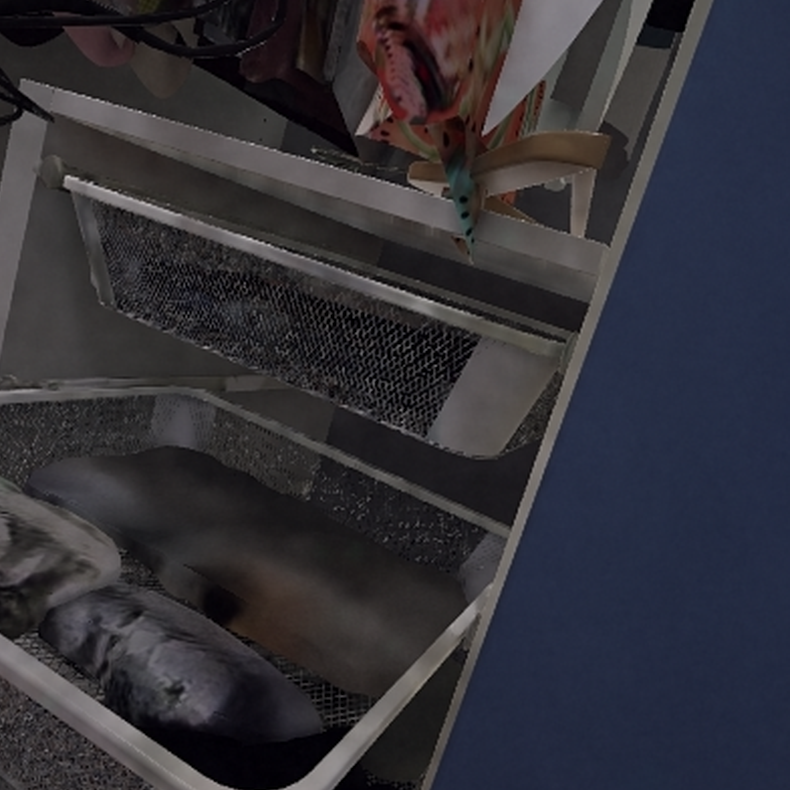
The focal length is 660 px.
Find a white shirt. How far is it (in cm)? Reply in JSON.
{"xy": [553, 13], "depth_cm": 27.4}
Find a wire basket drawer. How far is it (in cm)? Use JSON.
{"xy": [504, 371], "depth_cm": 41.6}
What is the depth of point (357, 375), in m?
0.468
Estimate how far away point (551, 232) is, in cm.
39.0
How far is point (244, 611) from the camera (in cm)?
47.3
